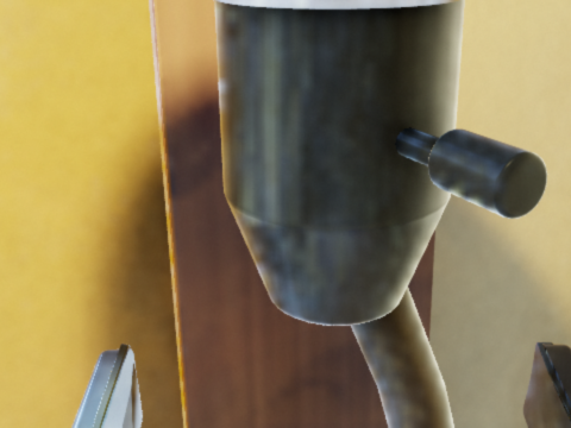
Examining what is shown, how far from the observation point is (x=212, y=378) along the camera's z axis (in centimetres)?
47.9

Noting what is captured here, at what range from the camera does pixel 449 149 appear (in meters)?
0.109

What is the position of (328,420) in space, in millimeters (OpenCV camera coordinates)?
(32, 153, 539)

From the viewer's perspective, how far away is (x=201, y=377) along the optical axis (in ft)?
1.556

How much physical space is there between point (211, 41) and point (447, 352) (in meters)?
0.330

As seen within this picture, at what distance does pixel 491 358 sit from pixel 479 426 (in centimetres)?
6.7

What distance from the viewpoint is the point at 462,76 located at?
51.7cm

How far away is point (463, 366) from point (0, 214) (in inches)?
15.46

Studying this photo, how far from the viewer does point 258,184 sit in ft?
0.428

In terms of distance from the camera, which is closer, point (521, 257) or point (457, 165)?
point (457, 165)

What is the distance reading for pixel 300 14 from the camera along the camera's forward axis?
0.378ft

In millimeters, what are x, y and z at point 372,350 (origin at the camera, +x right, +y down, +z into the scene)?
(19, 30, 160)

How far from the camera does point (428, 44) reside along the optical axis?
120 millimetres

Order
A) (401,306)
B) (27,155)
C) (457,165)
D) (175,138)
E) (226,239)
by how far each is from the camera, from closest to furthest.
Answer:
(457,165)
(401,306)
(27,155)
(175,138)
(226,239)

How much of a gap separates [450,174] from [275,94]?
0.033 metres

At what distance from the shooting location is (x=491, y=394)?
0.637 metres

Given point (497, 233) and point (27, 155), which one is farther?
point (497, 233)

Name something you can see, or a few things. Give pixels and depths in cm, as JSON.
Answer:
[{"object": "floor lamp", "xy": [295, 124], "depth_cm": 12.2}]
